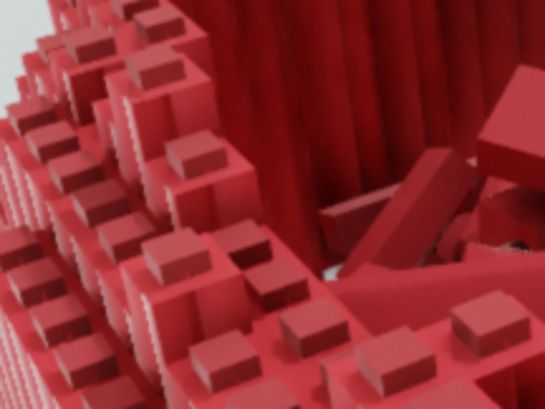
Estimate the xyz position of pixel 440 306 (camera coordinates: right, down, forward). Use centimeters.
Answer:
(1.8, 1.1, 16.5)

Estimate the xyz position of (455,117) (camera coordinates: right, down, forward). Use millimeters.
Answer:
(32, -15, 268)

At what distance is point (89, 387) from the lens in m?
0.14

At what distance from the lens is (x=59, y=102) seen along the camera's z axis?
175mm

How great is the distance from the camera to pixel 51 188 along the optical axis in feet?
0.52

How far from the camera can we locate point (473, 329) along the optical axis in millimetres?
110

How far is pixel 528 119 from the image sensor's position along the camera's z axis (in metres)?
0.20

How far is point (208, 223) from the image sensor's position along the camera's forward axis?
0.14m

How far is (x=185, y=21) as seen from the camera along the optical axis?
0.573ft

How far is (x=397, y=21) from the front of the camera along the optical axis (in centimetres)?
24.6

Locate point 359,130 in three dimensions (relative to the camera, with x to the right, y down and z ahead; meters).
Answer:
(0.014, -0.012, 0.242)

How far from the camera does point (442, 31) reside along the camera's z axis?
0.26m
